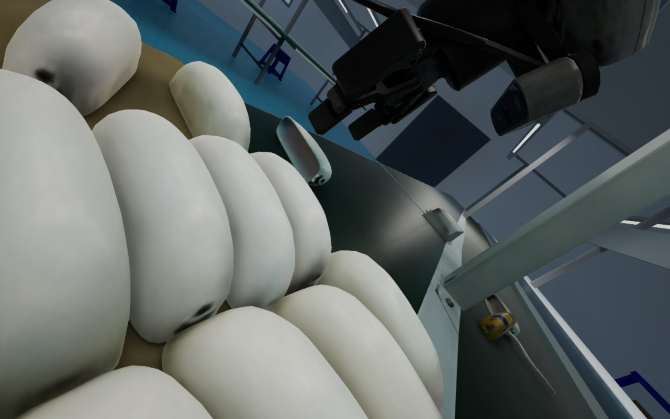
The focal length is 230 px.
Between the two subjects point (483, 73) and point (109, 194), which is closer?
point (109, 194)

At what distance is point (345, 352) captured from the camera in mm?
82

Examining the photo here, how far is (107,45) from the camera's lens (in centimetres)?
10.6

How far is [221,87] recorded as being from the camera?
0.149 metres

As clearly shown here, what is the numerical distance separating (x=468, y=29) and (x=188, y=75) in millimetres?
197

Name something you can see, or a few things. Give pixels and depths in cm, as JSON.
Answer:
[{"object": "grey metal post", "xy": [629, 185], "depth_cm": 21.9}, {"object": "yellow toy", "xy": [499, 324], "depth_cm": 33.8}]

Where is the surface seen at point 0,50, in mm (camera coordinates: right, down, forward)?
(-149, -71, 103)

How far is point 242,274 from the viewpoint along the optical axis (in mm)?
90

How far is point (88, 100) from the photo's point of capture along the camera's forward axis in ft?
0.346

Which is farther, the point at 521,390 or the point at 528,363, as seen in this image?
the point at 528,363

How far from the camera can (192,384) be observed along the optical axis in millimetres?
60

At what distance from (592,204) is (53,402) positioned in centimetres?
36.5

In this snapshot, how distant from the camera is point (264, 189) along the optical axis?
0.099 m

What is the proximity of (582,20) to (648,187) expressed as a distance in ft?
0.633

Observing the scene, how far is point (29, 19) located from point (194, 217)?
111mm

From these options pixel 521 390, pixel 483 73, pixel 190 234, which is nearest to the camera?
pixel 190 234

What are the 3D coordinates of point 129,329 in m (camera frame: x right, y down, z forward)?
(-0.062, 0.036, 0.069)

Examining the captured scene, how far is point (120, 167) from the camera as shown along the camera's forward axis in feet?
0.242
